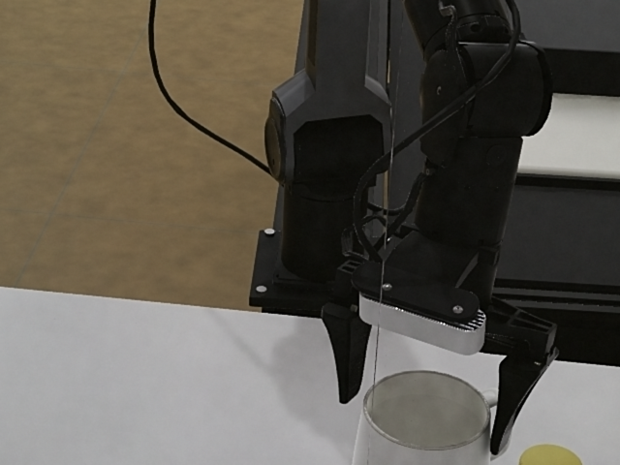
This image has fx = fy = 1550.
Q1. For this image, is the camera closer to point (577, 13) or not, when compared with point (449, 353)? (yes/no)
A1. No.

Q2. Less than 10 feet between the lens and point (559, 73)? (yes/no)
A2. Yes.

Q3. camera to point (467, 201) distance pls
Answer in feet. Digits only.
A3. 3.1

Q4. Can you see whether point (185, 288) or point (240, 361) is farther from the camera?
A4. point (185, 288)

